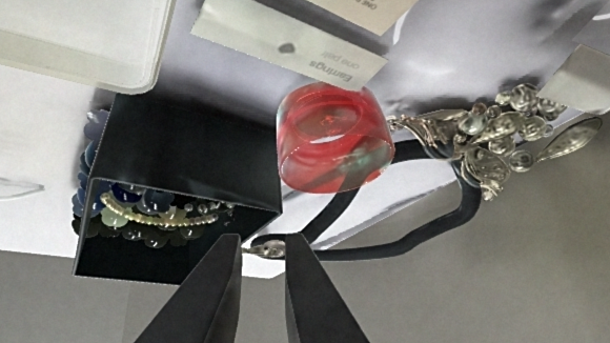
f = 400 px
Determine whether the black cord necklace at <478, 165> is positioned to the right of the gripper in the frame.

yes

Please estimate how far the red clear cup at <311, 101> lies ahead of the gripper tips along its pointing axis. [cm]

about 6 cm

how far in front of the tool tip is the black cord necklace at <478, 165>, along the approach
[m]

about 0.08 m

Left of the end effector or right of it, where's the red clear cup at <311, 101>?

right

